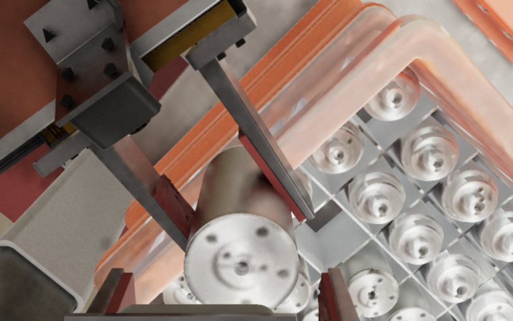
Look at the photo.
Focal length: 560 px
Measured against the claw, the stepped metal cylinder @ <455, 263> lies right.
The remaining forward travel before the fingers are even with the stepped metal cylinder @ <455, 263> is 20.9 centimetres.
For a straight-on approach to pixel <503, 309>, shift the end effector 18.8 centimetres right and 14.2 centimetres down.
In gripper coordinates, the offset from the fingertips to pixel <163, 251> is 4.8 centimetres left, 7.0 centimetres down and 16.1 centimetres forward.
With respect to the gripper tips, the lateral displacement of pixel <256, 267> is 0.9 centimetres right.
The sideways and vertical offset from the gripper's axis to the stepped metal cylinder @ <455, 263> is 15.1 centimetres right and 10.5 centimetres down.
